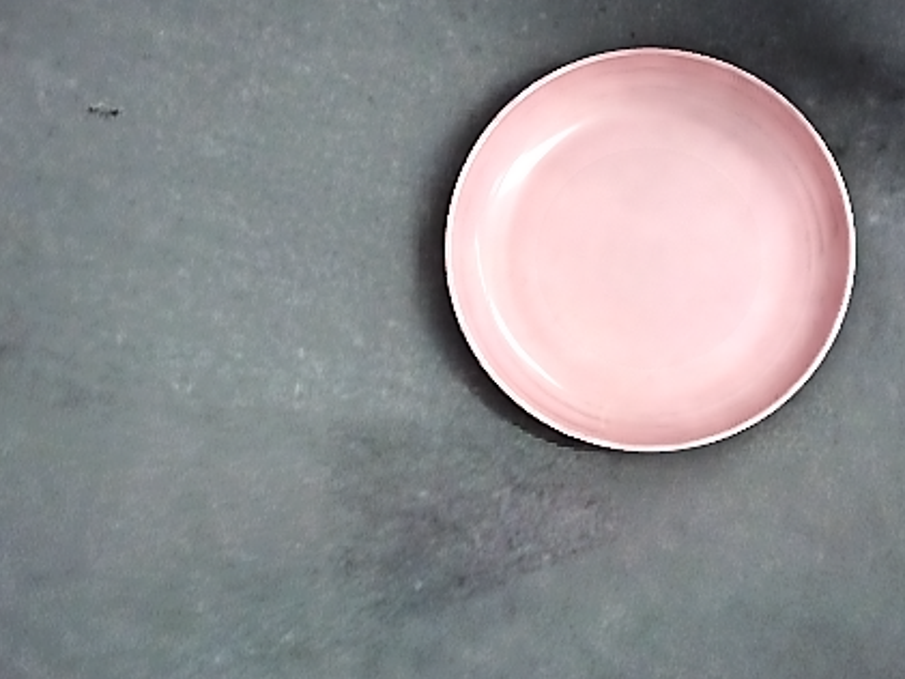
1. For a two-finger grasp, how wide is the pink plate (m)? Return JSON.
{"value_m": 0.20}
